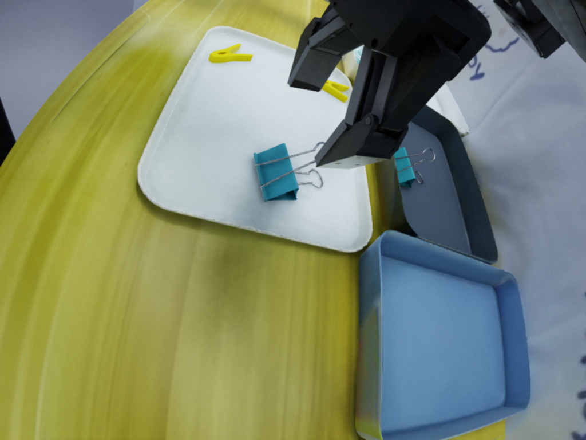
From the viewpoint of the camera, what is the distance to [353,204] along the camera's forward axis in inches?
12.04

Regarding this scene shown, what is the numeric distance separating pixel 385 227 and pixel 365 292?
0.086m

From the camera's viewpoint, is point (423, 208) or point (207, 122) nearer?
point (207, 122)

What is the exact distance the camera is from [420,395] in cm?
23.4

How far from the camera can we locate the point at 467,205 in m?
0.399

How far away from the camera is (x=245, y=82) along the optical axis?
327 mm

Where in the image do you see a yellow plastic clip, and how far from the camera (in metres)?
[329, 87], 0.381 metres

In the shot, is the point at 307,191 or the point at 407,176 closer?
the point at 307,191

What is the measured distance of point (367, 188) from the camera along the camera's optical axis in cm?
31.0

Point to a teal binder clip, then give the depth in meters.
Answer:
[273, 161], 0.266 meters

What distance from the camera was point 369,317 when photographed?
9.05 inches

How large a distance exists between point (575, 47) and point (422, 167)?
357 mm

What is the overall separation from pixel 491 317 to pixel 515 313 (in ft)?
0.128

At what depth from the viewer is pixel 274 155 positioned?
270mm

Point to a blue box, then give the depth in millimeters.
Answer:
(424, 343), 264 millimeters

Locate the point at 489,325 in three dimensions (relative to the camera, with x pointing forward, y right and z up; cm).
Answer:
(32.1, 26.0, -13.9)

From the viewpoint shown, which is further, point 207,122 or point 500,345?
point 500,345

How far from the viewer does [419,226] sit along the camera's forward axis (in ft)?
1.114

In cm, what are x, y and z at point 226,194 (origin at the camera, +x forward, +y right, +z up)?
(24.8, -5.6, 2.1)

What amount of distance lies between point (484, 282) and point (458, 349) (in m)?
0.120
